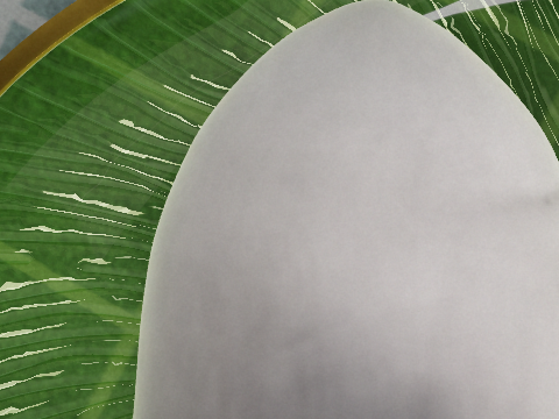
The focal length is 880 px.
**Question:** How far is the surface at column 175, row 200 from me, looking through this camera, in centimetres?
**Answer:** About 9.7 centimetres.

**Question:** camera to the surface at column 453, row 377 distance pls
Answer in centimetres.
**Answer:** About 8.3 centimetres.

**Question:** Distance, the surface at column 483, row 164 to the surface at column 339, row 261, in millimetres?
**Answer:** About 17 millimetres.

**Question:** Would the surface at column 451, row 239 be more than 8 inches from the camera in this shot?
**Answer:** No.

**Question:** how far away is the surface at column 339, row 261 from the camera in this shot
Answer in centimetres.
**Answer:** About 8.3 centimetres.

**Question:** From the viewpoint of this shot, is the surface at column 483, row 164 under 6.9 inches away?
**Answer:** Yes.

